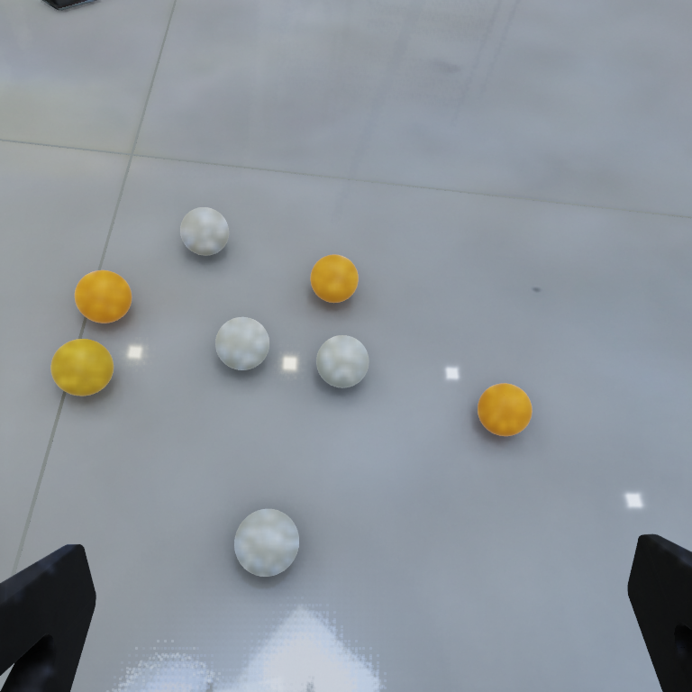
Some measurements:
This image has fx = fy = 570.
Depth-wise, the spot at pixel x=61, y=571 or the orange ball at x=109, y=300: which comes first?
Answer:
The spot at pixel x=61, y=571, it seems.
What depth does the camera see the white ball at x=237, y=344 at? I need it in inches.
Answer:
About 16.4in.
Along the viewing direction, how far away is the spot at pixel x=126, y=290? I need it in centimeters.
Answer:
Around 43.6cm.
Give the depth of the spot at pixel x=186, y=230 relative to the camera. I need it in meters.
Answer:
Maybe 0.474m.
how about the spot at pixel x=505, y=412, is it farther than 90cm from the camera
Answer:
No.
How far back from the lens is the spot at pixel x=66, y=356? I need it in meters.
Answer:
Close to 0.389m.
